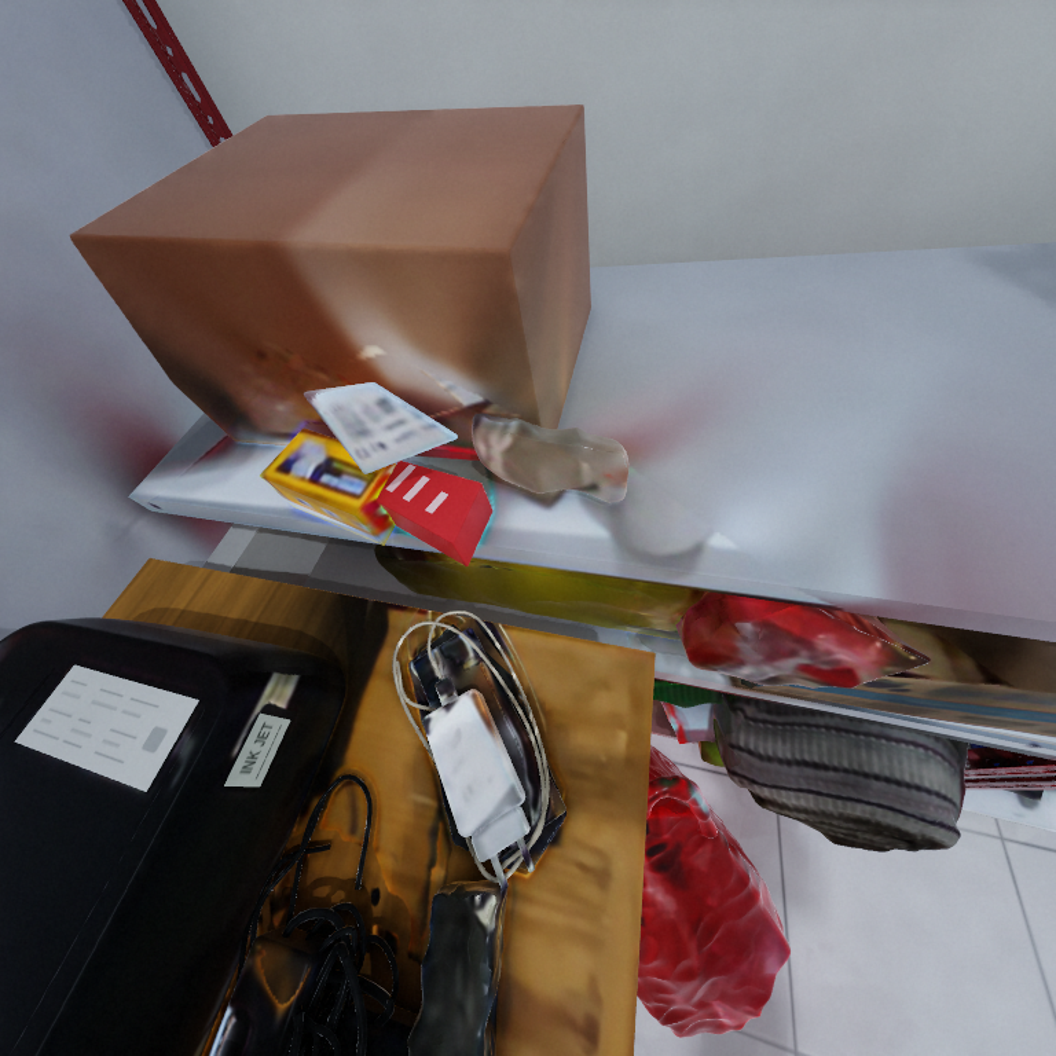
Sanity check: how long is the clear bag at x=519, y=457 really? Answer in a sentence.
Measured end to end, the clear bag at x=519, y=457 is approximately 4.3 in.
Judging by the image, how wide do you think the small red box at x=424, y=498 is? Answer in a sentence.
The true width of the small red box at x=424, y=498 is 2.2 in.
Can you estimate how wide the clear bag at x=519, y=457 actually is? Answer in a sentence.
The physical width of the clear bag at x=519, y=457 comes out to 1.9 in.
Tell me the actual length of the small red box at x=424, y=498. Answer in a sentence.
The object referred to as the small red box at x=424, y=498 is roughly 3.3 in long.
